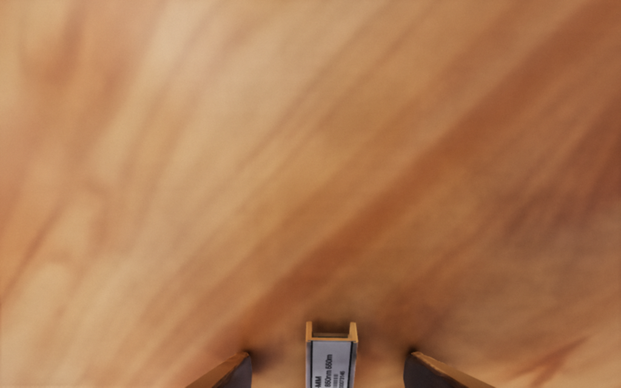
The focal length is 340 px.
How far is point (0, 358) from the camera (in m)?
0.102
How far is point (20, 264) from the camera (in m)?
0.085
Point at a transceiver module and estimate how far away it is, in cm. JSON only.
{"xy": [327, 368], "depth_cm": 8.9}
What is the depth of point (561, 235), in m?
0.078
